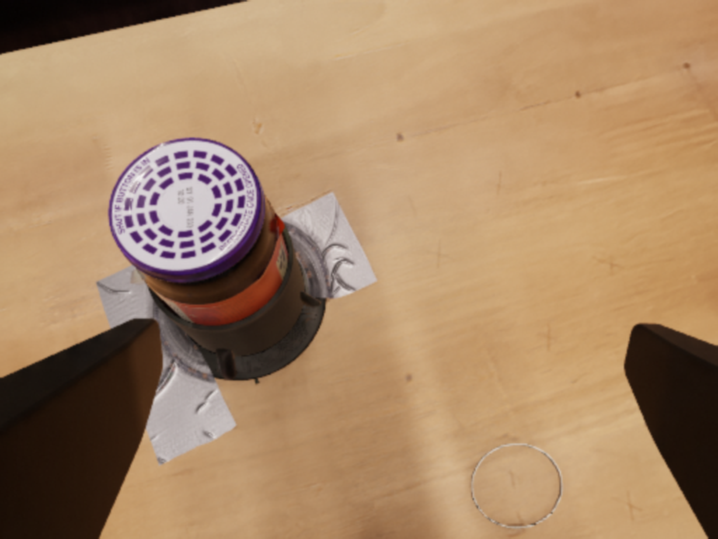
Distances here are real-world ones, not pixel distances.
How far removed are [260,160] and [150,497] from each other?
0.225m

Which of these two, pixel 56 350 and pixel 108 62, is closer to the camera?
pixel 56 350

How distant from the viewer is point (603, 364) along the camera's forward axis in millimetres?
370

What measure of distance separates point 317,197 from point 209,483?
19.2cm

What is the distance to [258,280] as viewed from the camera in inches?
11.17

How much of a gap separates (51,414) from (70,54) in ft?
1.485

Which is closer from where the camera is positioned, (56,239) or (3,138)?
(56,239)

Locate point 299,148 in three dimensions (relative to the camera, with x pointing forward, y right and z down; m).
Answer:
(0.422, -0.042, -0.085)

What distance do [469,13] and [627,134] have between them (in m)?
0.151

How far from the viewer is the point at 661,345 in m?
0.101

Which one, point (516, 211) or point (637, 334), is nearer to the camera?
point (637, 334)

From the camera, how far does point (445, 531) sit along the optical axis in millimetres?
338

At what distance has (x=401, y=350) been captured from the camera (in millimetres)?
373

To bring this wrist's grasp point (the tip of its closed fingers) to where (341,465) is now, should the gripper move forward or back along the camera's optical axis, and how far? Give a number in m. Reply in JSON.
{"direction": "forward", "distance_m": 0.238}

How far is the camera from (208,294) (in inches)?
10.71

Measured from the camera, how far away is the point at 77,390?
0.262 ft

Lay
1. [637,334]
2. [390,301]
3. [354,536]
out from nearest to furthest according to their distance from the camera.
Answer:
[637,334], [354,536], [390,301]

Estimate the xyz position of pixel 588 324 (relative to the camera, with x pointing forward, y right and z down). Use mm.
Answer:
(379, 144, 35)

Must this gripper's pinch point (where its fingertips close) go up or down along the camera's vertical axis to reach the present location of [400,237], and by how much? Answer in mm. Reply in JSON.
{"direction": "up", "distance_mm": 36}

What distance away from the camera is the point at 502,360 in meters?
0.371

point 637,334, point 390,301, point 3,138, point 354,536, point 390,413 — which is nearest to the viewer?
point 637,334

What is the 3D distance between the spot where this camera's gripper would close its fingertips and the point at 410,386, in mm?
261

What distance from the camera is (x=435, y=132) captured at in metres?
0.426

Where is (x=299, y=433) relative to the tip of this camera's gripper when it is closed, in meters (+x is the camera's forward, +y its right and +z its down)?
(0.244, -0.042, 0.082)

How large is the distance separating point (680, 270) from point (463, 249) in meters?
0.141

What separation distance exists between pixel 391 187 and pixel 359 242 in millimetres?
46

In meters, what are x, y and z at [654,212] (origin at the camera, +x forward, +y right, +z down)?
(0.405, 0.199, -0.038)
